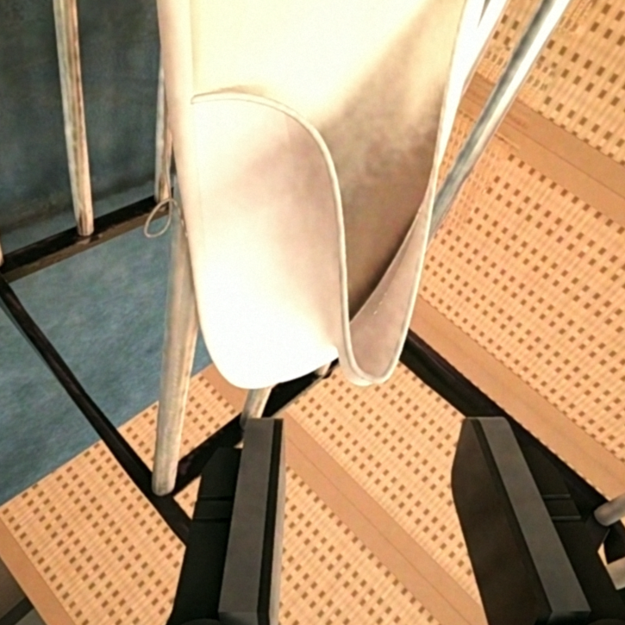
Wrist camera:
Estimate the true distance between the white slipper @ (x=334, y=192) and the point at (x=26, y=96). They're about 0.262 meters apart.
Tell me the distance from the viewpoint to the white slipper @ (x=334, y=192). Around 0.103 meters.
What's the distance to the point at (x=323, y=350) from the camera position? The point at (x=323, y=350) sits about 0.188 meters away.
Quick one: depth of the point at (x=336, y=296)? I'd say 0.147 meters.
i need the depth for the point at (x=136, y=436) It's roughly 1.036 meters from the lens.
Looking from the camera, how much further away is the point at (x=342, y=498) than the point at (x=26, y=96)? The point at (x=342, y=498) sits 0.694 meters further back.
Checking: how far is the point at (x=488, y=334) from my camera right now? The point at (x=488, y=334) sits about 0.987 meters away.
